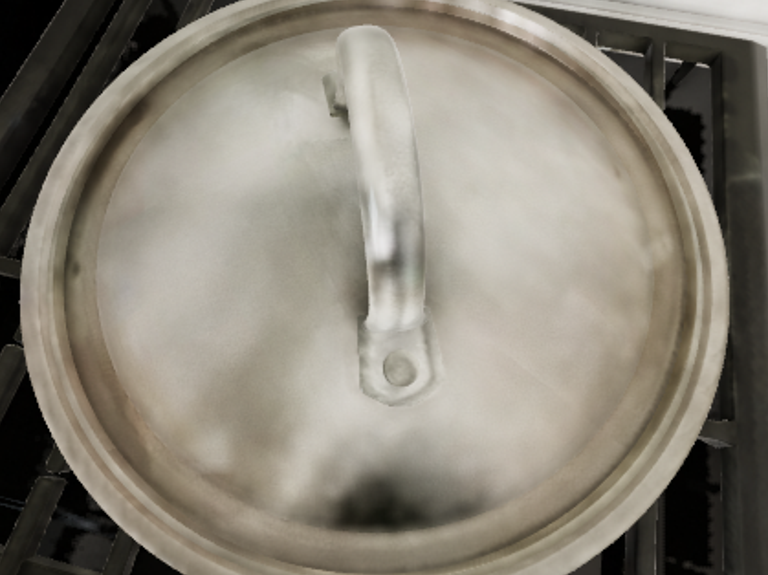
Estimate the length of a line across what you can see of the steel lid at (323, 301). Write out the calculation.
True span ≈ 18.8 cm
Edges: (20, 301), (729, 301)
Span in pixels = 729 − 20 = 709 px
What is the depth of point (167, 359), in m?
0.112
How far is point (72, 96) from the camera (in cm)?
31.3
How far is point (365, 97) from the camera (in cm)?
7.8
